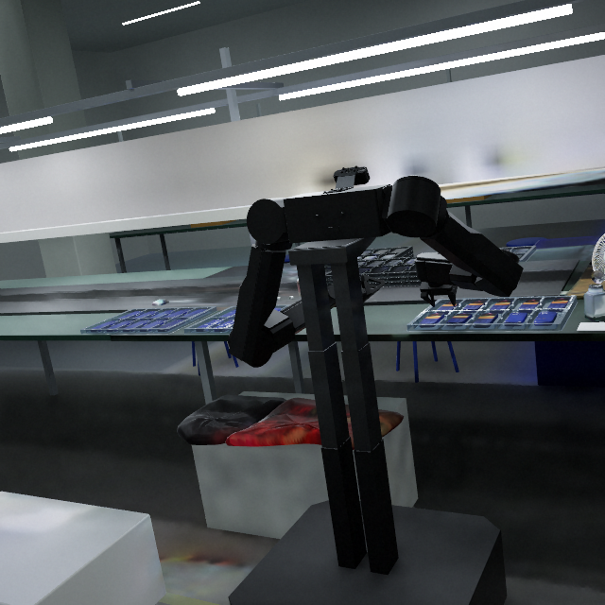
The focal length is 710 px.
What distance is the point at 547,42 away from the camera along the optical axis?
2.90 metres

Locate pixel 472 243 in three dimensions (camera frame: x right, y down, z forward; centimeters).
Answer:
(42.9, -14.9, 178.4)

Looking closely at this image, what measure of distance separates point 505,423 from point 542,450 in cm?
31.7

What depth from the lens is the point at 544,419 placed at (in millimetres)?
3220

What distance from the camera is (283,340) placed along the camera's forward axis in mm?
2034

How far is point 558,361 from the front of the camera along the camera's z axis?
355.0 cm

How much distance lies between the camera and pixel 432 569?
1849 mm

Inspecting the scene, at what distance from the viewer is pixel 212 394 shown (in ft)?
10.06

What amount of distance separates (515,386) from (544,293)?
1.36 m

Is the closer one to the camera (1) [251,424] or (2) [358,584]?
(2) [358,584]

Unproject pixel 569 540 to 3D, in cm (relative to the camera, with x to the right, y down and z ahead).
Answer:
(86.7, 77.2, 229.3)

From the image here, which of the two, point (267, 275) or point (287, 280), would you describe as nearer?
point (267, 275)

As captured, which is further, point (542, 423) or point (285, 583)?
point (542, 423)

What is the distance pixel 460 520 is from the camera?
2058 millimetres

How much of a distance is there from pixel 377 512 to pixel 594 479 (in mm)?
1221

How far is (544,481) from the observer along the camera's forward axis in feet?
8.78

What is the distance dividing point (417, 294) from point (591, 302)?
2.430ft
